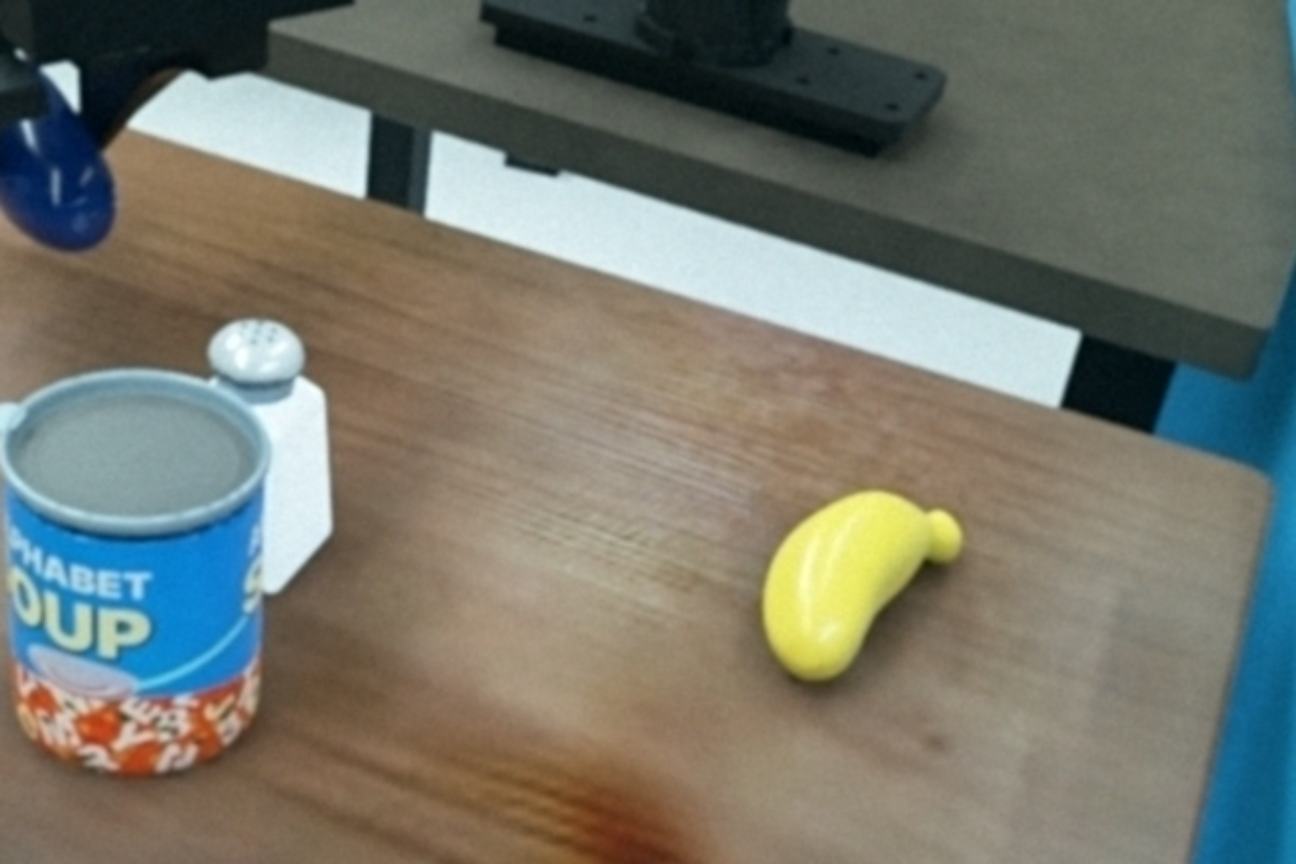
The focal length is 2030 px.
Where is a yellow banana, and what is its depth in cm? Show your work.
Pixel: (862, 560)
Edges: (801, 525), (882, 606)
Size in the image = √((882 - 801)² + (606 - 525)²) = 115 px
True size ≈ 3.4 cm
Distance from the camera = focal length · true size / size in the image = 2030 · 3.4 / 115 = 60.0 cm
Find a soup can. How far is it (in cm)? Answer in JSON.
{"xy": [181, 424], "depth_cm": 52.7}
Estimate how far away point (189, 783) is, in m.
0.532
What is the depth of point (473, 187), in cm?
245.4
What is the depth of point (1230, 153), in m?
0.895
